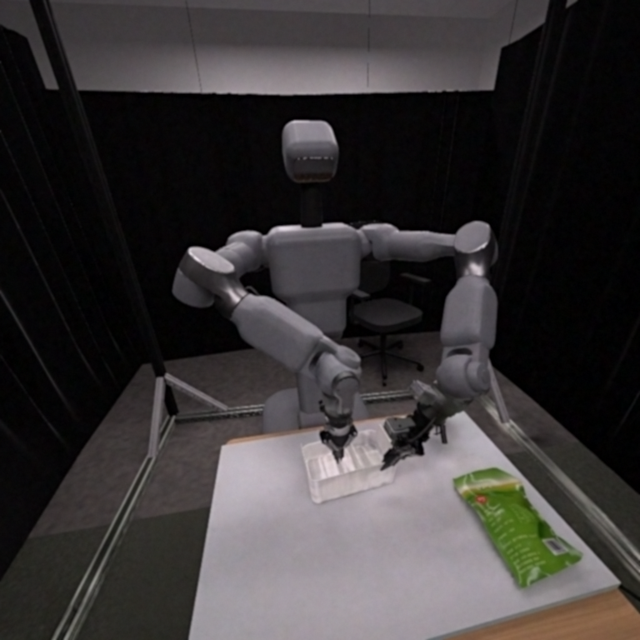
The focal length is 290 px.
Can you tell if the office chair at (399, 312) is more than 4 meters away from the camera?
A. No
B. Yes
A. No

How far does the camera sit from the green plastic food bag at (529, 542)?
A. 0.57 meters
B. 0.95 meters
C. 1.59 meters
A. 0.57 meters

closest to cam between the spot at pixel (15, 422) and the spot at pixel (177, 592)?
A. the spot at pixel (177, 592)
B. the spot at pixel (15, 422)
A. the spot at pixel (177, 592)

Is the spot at pixel (505, 587) further back in the scene than the spot at pixel (227, 365)?
A. Yes
B. No
B. No

Distance, the office chair at (399, 312) to the green plastic food bag at (529, 542)?
A. 1.67 meters
B. 1.09 meters
A. 1.67 meters

